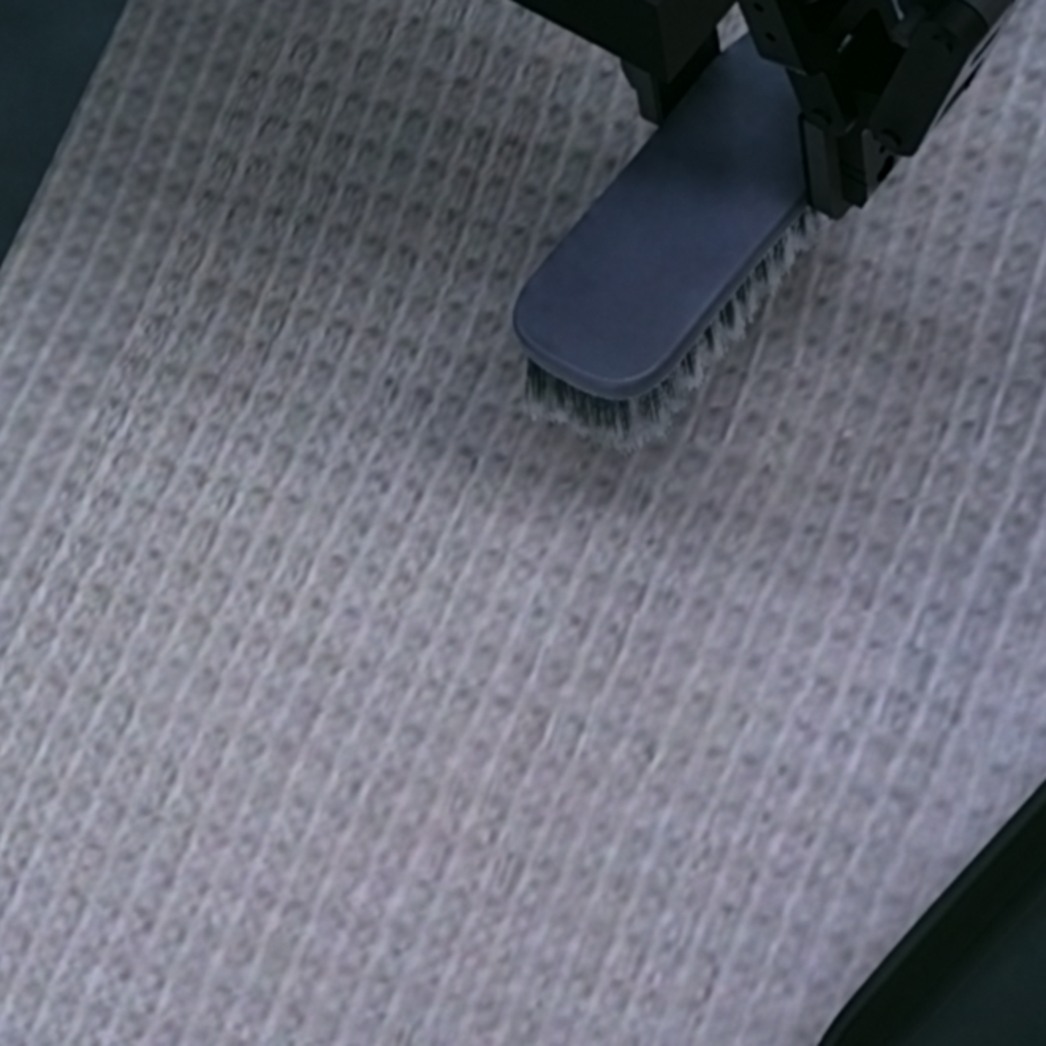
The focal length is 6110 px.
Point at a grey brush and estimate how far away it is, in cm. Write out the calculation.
Pixel: (586, 352)
Opposite edges: (601, 194), (751, 315)
Size in the image = sqrt((751 - 601)^2 + (315 - 194)^2) = 193 px
Real size ≈ 4.3 cm
Distance = focal length * real size / size in the image = 6110 * 4.3 / 193 = 136.1 cm
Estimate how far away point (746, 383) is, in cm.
136.5
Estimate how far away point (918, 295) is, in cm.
137.3
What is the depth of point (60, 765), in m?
1.33
